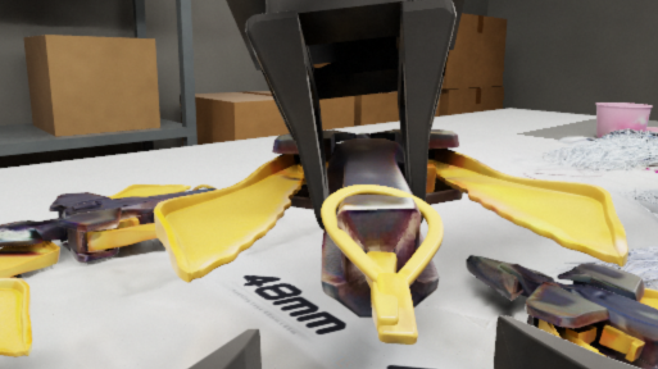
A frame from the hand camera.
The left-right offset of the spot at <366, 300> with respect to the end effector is 0.002 m to the left.
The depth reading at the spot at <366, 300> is 0.130 m.
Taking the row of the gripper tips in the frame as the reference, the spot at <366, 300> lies above it.
